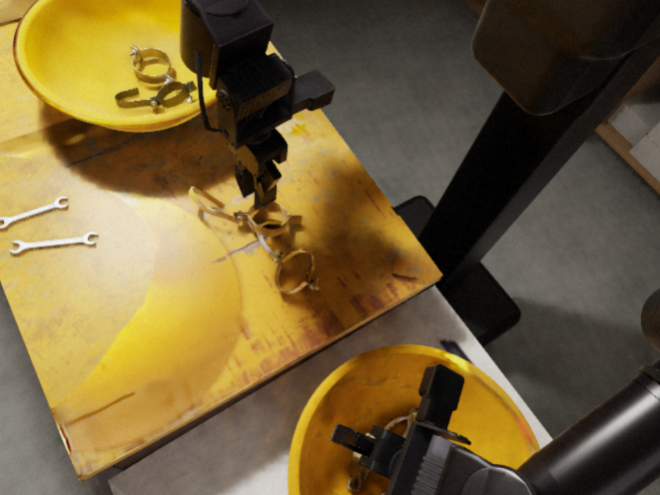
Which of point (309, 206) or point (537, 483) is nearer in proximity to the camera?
point (537, 483)

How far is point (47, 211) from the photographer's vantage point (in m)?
0.849

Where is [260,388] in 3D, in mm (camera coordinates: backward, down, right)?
(-877, 245, -121)

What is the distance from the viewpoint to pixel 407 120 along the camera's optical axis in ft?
7.576

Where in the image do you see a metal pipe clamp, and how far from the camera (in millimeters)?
(272,232), 861 millimeters

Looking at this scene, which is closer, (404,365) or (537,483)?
(537,483)

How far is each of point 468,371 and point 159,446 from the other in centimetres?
51.3

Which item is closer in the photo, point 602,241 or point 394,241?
point 394,241

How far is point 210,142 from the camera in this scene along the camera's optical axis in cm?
96.3

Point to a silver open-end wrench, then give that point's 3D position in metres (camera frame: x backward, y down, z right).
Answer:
(80,240), at (-0.829, -0.012, -0.406)

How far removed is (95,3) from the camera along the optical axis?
3.218ft

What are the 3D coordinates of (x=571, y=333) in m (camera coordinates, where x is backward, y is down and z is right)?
(-1.911, 0.326, 0.910)

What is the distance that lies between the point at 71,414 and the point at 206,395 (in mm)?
184

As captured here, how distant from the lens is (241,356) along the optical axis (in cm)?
78.0

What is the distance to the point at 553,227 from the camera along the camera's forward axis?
2.136 metres

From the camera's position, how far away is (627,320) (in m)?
1.970

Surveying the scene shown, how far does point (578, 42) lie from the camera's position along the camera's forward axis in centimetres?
60.2

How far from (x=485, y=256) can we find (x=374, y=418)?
4.284 feet

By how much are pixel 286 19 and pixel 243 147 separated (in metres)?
2.051
